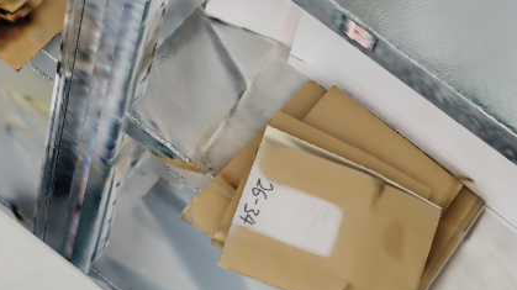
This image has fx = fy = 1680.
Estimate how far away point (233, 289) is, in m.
2.352
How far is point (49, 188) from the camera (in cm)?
219.8
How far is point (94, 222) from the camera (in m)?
2.192
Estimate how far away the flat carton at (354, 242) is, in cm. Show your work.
Actual size ≈ 22.4 cm
Edge pixels: (242, 195), (423, 272)
Size in pixels = √((423 − 242)² + (272 − 195)²) = 197 px
Distance from the camera = focal length × actual size / size in pixels = 1680 × 22.4 / 197 = 191.0 cm
